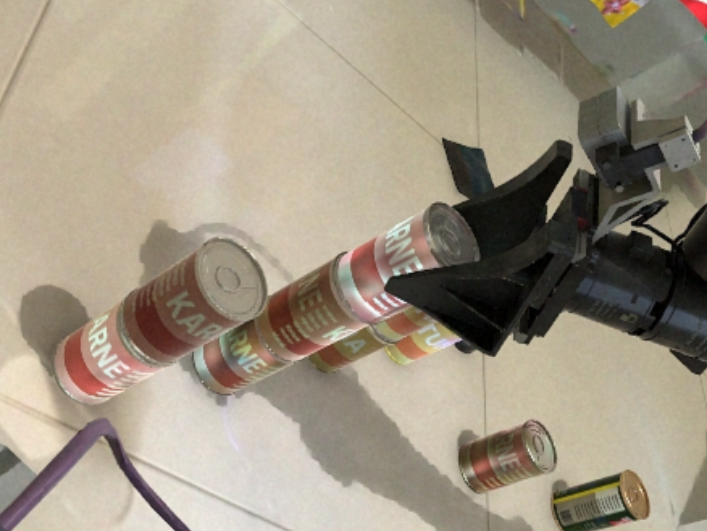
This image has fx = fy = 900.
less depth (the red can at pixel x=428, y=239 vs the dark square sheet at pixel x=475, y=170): the red can
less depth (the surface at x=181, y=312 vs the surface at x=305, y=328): the surface at x=181, y=312
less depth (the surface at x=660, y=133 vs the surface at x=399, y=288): the surface at x=660, y=133
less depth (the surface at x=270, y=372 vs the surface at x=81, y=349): the surface at x=81, y=349
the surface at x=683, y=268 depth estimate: 55 centimeters
